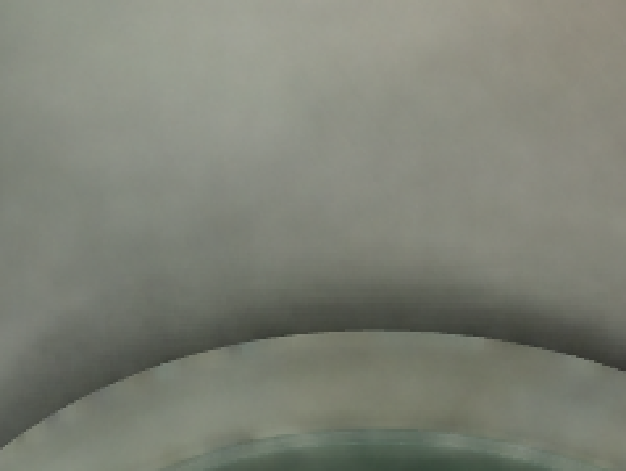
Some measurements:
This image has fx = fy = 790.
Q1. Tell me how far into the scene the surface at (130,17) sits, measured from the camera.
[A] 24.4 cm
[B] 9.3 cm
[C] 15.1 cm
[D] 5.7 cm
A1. B

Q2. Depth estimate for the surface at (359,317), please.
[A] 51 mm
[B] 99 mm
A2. B

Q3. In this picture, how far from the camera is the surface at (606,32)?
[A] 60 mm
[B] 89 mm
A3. B

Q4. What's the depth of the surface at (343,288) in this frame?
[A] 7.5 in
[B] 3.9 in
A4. B

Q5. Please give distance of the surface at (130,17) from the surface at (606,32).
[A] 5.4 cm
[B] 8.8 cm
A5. A

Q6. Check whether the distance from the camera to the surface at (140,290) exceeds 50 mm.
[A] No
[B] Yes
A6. B

